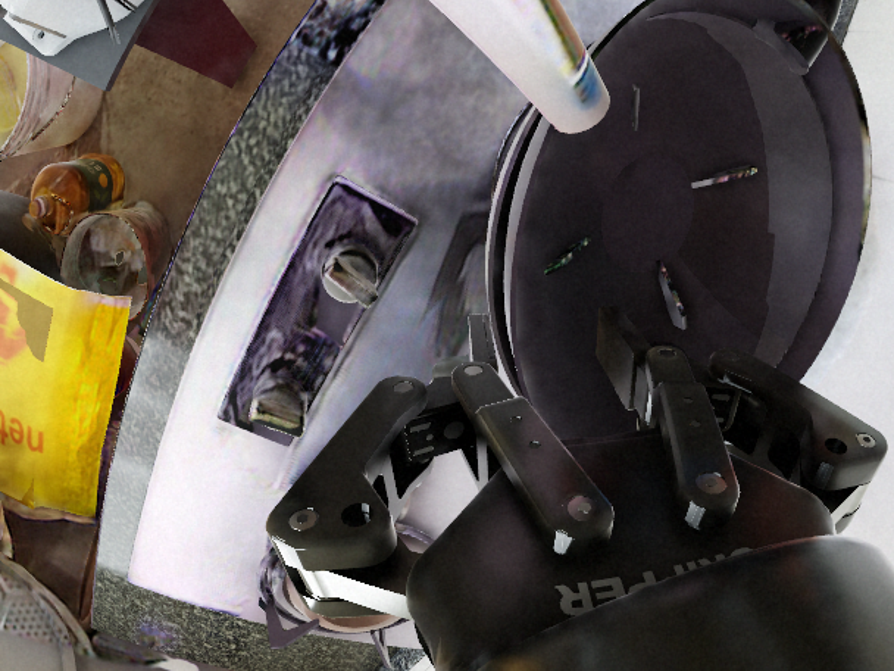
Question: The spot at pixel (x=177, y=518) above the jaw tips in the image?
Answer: No.

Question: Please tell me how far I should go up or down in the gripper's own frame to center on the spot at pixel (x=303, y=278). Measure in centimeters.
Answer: down: 2.6

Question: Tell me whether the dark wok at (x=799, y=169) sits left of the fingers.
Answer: No.

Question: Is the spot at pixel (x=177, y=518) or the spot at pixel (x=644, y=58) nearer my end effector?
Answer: spot at pixel (x=644, y=58)

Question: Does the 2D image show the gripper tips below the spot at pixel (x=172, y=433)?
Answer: No.

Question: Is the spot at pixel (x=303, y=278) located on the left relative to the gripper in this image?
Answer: Yes.

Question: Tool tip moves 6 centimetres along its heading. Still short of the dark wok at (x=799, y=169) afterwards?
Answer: Yes.

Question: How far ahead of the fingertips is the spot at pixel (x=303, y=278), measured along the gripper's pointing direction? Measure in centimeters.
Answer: 14.6

